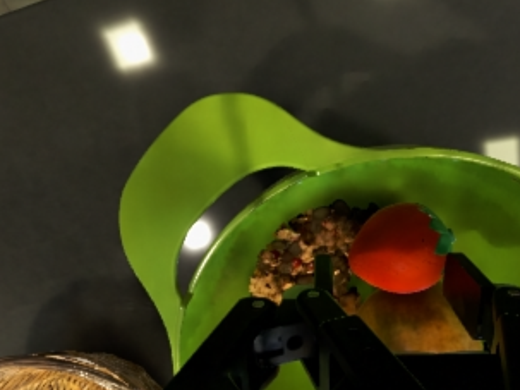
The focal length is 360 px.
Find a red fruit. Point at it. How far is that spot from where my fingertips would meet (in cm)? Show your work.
Where the fingertips would meet: pixel (388, 270), depth ≈ 17.1 cm
Red fruit: pixel (388, 249), depth ≈ 17.0 cm
Ahead = object depth − fingertip depth = 17.0 − 17.1 = -0.1 cm
Right of the fingertips ≈ 0.1 cm
Down from the fingertips ≈ -0.9 cm
Distance = √(ahead² + right² + down²) = √((-0.1)² + 0.1² + (-0.9)²) = 0.9 cm
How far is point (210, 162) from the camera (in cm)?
12.8
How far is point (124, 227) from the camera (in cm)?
14.3
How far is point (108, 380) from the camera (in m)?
0.196
